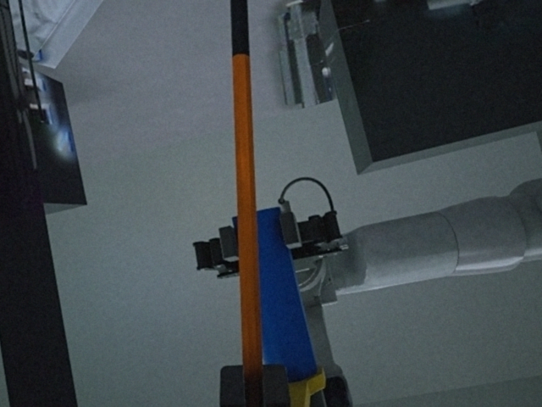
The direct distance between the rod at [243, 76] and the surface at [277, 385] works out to 11.1cm.
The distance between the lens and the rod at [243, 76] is 18.3cm.
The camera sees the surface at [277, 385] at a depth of 15.2cm.
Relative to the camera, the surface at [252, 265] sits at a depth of 16.9cm.
